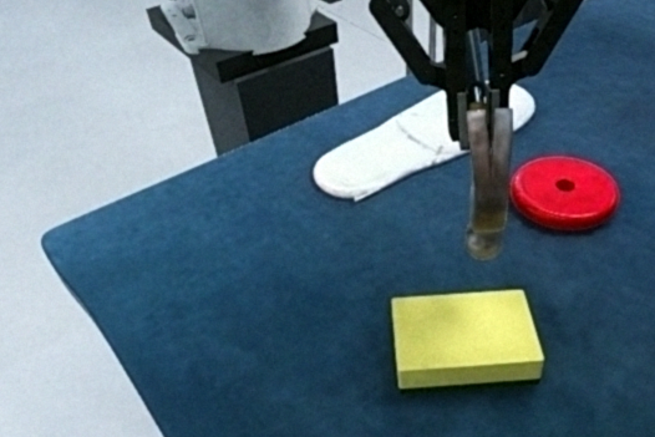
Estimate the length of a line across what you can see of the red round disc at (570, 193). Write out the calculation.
True size ≈ 9.4 cm
Edge pixels: (510, 187), (618, 199)
Apparent size = √((618 − 510)² + (199 − 187)²) = 109 px
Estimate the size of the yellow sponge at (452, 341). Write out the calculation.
True size ≈ 9.7 cm
Edge pixels: (394, 346), (536, 336)
Apparent size = √((536 − 394)² + (346 − 336)²) = 142 px
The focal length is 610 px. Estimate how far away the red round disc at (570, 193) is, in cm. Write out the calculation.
Distance = focal length × true size / apparent size = 610 × 9.4 / 109 = 52.6 cm
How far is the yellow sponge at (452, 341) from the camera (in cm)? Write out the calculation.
Distance = focal length × true size / apparent size = 610 × 9.7 / 142 = 41.7 cm
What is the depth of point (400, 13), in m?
0.354
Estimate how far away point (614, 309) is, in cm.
46.5
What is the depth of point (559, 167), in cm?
56.5
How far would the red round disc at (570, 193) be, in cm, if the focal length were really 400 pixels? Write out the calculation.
Distance = focal length × true size / apparent size = 400 × 9.4 / 109 = 34.5 cm
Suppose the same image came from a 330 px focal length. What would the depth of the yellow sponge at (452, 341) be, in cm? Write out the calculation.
Distance = focal length × true size / apparent size = 330 × 9.7 / 142 = 22.5 cm
